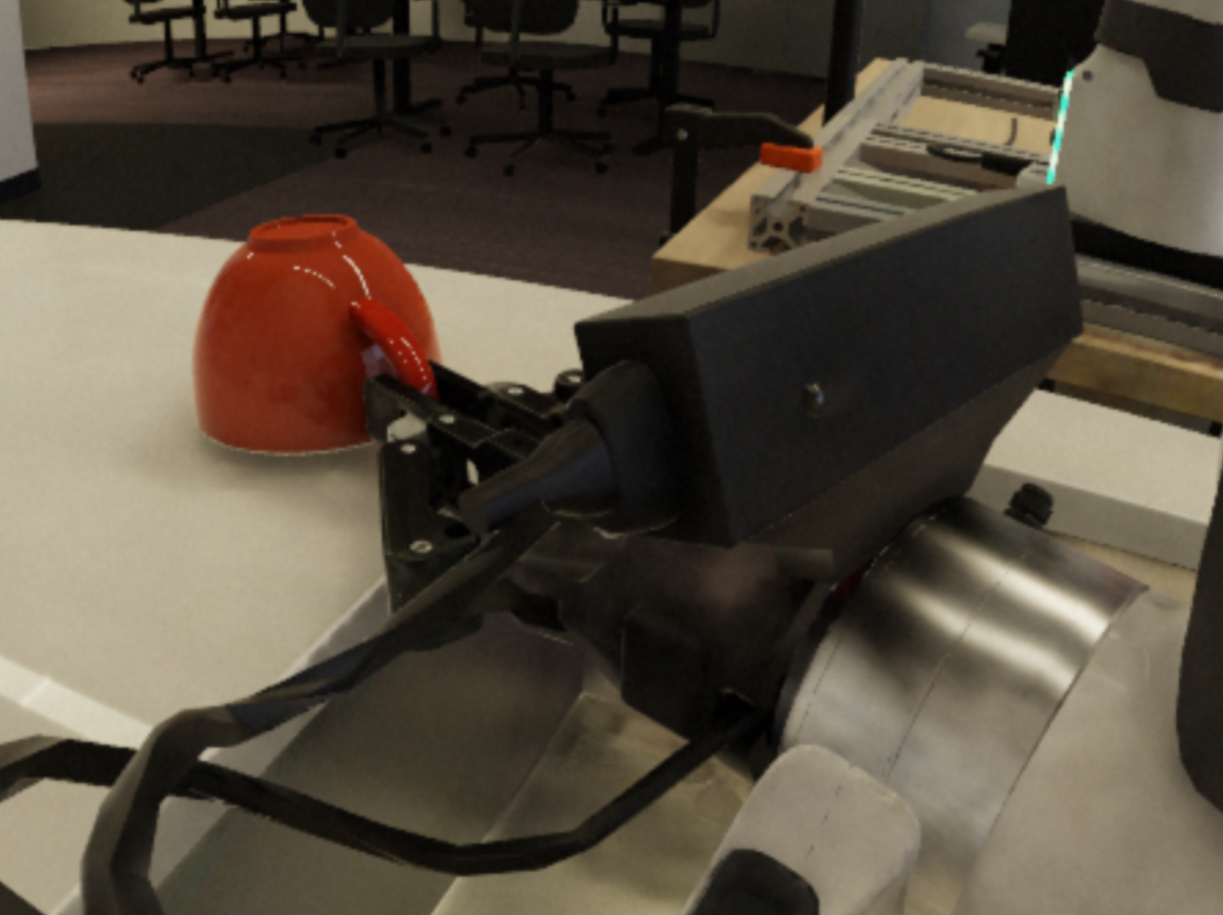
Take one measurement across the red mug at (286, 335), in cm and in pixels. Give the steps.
Real size: about 8.4 cm
Opposite edges: (195, 335), (439, 335)
Size in the image = 439 - 195 = 244 px
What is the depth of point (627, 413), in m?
0.15
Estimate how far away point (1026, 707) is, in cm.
18.0
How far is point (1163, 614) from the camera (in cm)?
18.6
